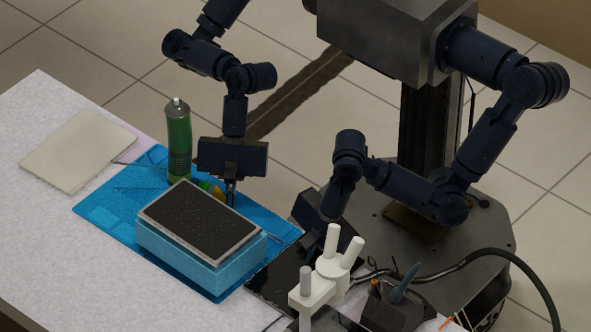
- Tell me how long the blue heating machine is, end to end.
- 0.28 m
- Quick one: depth of the white grey stand located at (x=310, y=295)?
- 3.98 m
- I need the width of the blue heating machine.
- 0.18 m
- Could you estimate how far the off-white rectangular slab located at (x=91, y=150) is from the camera?
- 4.69 m
